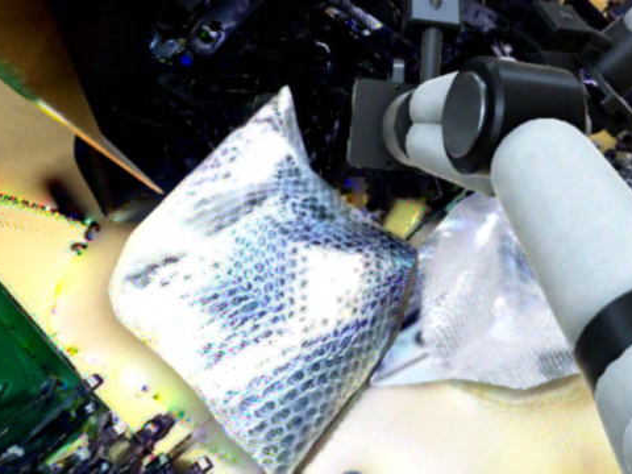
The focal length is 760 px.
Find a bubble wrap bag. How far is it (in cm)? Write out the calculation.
Pixel: (252, 219)
Edge pixels: (182, 180), (367, 378)
Span in the image = √((367 - 182)² + (378 - 180)²) = 271 px
Actual span ≈ 21.9 cm
Distance from the camera = focal length · actual span / span in the image = 760 · 21.9 / 271 = 61.4 cm
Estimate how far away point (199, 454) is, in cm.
57.9
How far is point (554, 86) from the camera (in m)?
0.394
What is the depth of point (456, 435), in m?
0.584
